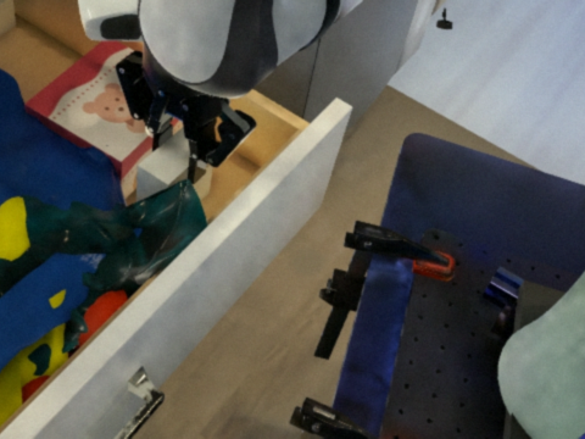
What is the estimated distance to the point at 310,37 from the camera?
539mm

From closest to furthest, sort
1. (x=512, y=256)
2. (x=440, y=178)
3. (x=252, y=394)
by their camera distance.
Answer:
1. (x=512, y=256)
2. (x=440, y=178)
3. (x=252, y=394)

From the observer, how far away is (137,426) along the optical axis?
65.9 cm

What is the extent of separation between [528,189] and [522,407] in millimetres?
319

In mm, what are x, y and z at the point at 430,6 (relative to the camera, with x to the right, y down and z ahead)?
(347, -534, 2105)

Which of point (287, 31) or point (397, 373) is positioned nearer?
point (287, 31)

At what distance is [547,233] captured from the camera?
89.5 cm

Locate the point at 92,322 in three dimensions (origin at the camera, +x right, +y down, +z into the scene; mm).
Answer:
(-160, 82, 668)

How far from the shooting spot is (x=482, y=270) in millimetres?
831

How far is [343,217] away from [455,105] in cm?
50.5

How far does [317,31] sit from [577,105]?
5.975 feet

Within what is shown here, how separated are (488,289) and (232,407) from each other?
817mm

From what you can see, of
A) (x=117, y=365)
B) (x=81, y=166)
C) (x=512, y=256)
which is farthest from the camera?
(x=512, y=256)

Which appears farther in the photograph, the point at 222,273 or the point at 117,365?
the point at 222,273

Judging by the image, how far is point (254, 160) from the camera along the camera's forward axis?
0.90 metres

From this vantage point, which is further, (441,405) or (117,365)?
(441,405)

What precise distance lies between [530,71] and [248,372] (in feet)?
3.98

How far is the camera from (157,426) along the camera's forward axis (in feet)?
4.83

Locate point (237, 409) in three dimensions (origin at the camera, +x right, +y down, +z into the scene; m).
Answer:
(-0.100, 0.343, 1.516)

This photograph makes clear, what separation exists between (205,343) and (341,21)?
64.6 cm

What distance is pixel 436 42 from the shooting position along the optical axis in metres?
2.27

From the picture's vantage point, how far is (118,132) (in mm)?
808

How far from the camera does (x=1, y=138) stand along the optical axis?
0.78 metres
